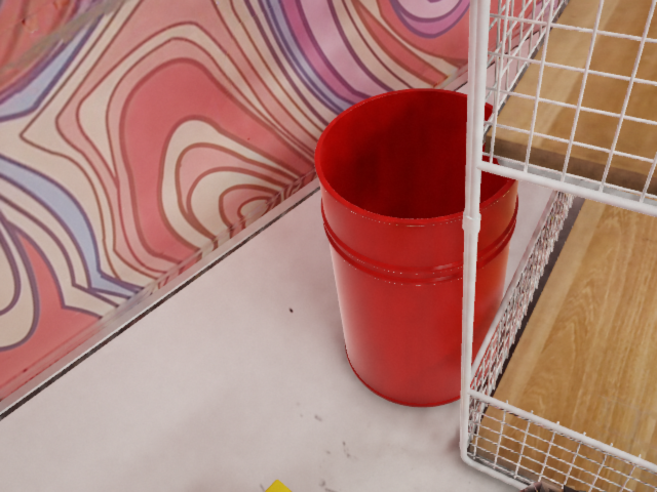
Between the white wire shelf at column 580, row 75 and pixel column 324, row 424, the one closer to the camera is the white wire shelf at column 580, row 75.
In this image, the depth of pixel column 198, row 252 is roughly 0.577 m.
In camera coordinates, pixel column 373, row 448 has a depth of 0.417 m.
The depth of pixel column 257, row 87 is 0.539 m.
